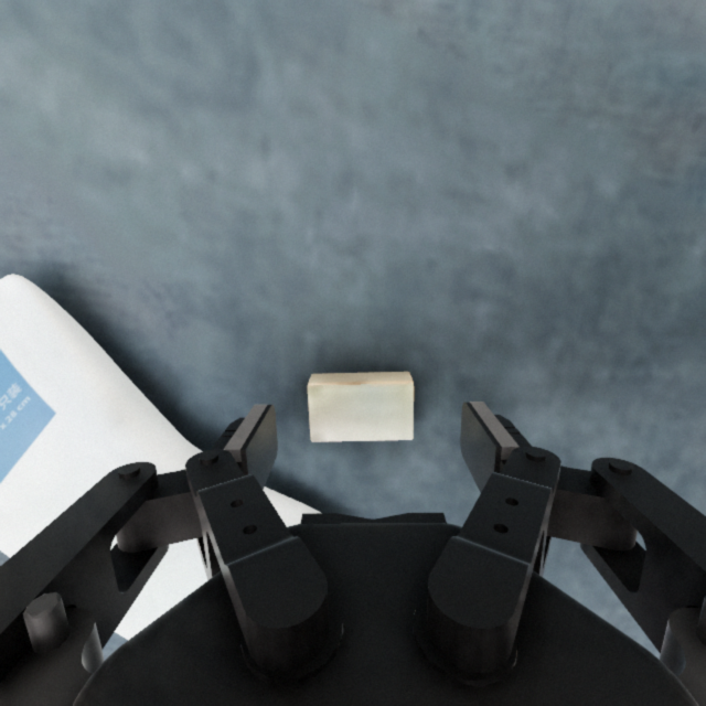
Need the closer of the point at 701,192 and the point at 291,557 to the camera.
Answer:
the point at 291,557
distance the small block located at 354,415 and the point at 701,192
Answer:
approx. 153 mm
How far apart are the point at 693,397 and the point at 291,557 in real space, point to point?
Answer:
approx. 185 mm
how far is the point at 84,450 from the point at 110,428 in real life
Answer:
approx. 12 mm
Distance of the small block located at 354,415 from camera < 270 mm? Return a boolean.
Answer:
true
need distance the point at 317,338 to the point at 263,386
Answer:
approx. 32 mm
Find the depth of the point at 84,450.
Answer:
approx. 143 mm
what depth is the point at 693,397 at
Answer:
approx. 166 mm
